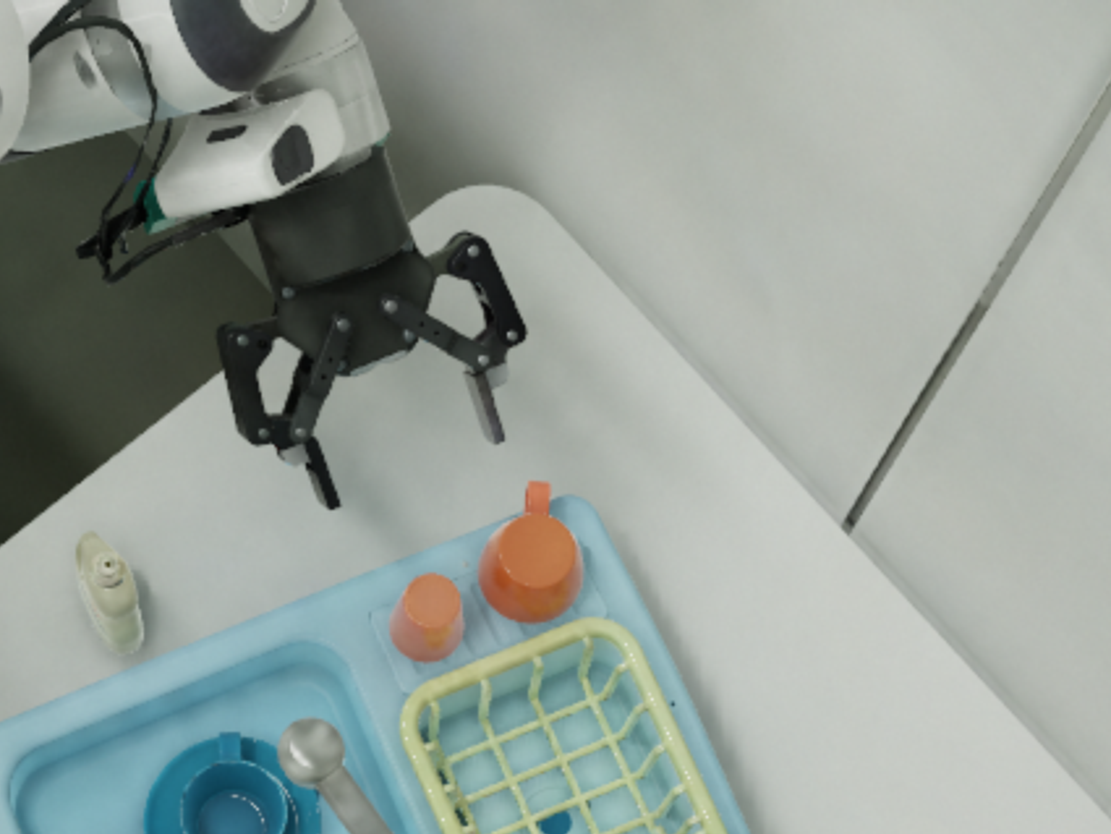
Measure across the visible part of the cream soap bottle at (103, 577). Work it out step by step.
Physical size ≈ 7.6 cm
Edges: (88, 531), (129, 653)
Apparent size = √((129 − 88)² + (653 − 531)²) = 129 px
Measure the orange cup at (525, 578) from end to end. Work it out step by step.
Physical size ≈ 6.2 cm
Edges: (501, 613), (564, 524)
Apparent size = √((564 − 501)² + (613 − 524)²) = 109 px
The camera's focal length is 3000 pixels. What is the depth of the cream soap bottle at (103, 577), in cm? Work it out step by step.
Distance from the camera = focal length × physical size / apparent size = 3000 × 7.6 / 129 = 176.7 cm
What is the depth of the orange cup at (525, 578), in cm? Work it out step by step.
Distance from the camera = focal length × physical size / apparent size = 3000 × 6.2 / 109 = 170.6 cm
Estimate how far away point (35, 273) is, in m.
2.492
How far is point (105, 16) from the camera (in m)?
1.298
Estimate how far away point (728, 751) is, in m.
1.740
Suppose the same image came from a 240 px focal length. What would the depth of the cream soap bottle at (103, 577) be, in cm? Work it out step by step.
Distance from the camera = focal length × physical size / apparent size = 240 × 7.6 / 129 = 14.1 cm
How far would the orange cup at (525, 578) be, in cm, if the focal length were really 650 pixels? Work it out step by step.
Distance from the camera = focal length × physical size / apparent size = 650 × 6.2 / 109 = 37.0 cm
